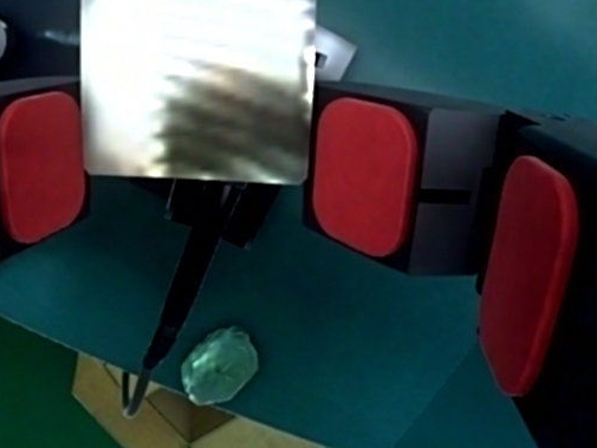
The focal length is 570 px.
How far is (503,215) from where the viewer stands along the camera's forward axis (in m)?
0.092

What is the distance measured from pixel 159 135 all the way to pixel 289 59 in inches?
1.49

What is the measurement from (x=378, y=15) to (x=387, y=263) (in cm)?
19.9

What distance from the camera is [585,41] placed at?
12.10 inches

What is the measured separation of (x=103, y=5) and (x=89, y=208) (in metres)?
0.056

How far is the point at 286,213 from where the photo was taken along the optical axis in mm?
319

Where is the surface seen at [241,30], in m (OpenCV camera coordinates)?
(-0.013, -0.047, 0.133)

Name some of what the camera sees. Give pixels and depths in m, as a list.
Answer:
- small white carton (238, 64): 0.135 m

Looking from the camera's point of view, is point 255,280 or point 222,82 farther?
point 255,280

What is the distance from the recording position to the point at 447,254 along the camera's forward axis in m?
0.127

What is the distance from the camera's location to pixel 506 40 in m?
0.302

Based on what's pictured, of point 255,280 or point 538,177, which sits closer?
point 538,177

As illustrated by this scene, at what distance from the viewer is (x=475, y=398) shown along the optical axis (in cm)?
38.6

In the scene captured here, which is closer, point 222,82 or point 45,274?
point 222,82

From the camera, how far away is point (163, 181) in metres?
0.298

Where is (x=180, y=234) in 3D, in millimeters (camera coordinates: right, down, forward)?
(-67, 6, 315)

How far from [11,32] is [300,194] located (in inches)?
7.05

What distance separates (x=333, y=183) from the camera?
0.450ft
